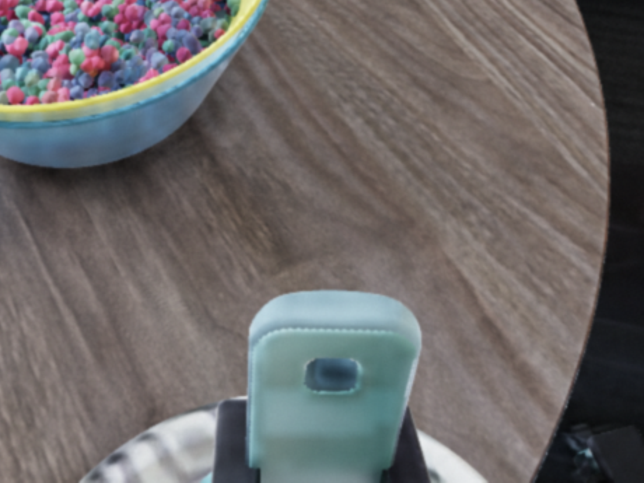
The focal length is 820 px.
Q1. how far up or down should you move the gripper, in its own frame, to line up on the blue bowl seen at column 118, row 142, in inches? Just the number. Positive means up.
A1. -0.8

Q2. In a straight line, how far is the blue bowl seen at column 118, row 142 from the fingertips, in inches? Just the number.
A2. 7.5

